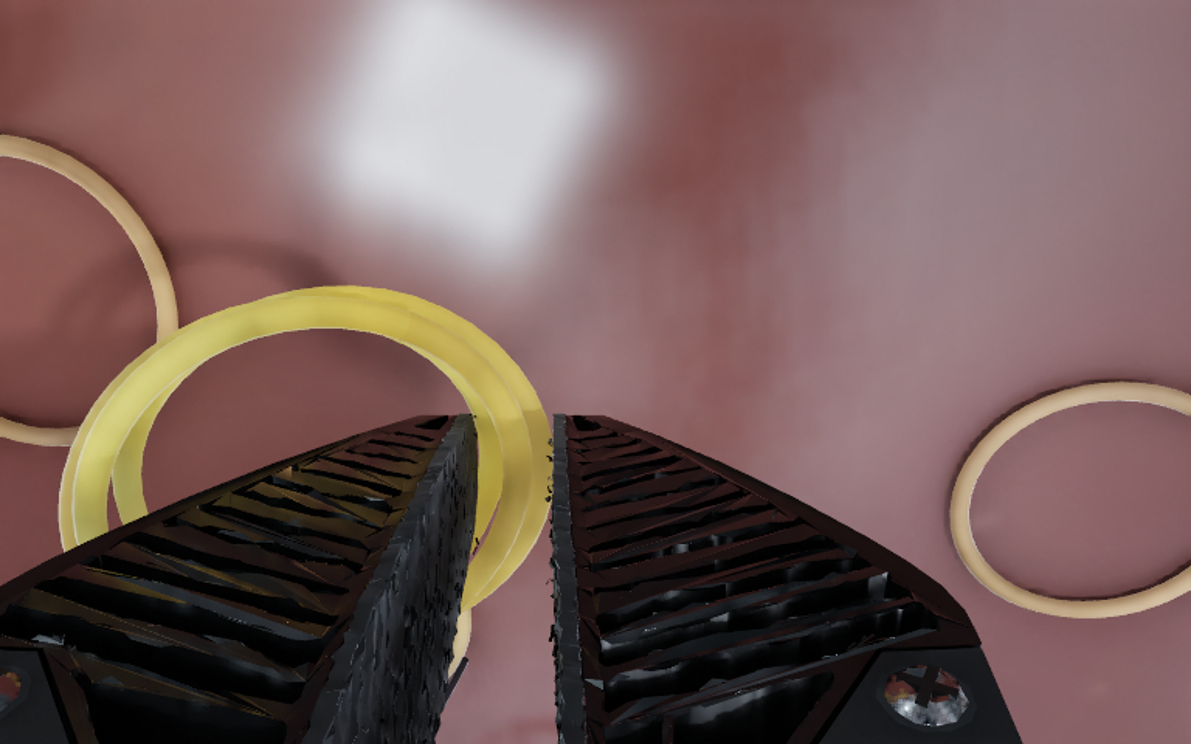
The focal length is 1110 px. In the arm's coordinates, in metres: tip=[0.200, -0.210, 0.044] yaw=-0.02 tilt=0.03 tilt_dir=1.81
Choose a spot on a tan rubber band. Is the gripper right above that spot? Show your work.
Tan rubber band: at (76, 172)
Spot straight below the gripper: (542, 286)
Error right in the image: about -0.066 m
Error up in the image: about 0.018 m
Image right, in the arm's axes = (cos(yaw), sin(yaw)) = (cos(-0.02), sin(-0.02)) = (1.000, -0.020)
Image up, in the arm's axes = (-sin(yaw), cos(yaw)) = (0.020, 1.000)
Move = error right * image right + error up * image up = -0.066 * (1.000, -0.020) + 0.018 * (0.020, 1.000) = (-0.066, 0.019) m
Target = tip + move = (0.200, -0.210) + (-0.066, 0.019) = (0.134, -0.191) m
Length of the move = sqrt((-0.066)^2 + 0.019^2) = 0.069 m
Lined up (within 0.02 m)? 0.069 >= 0.02, so no
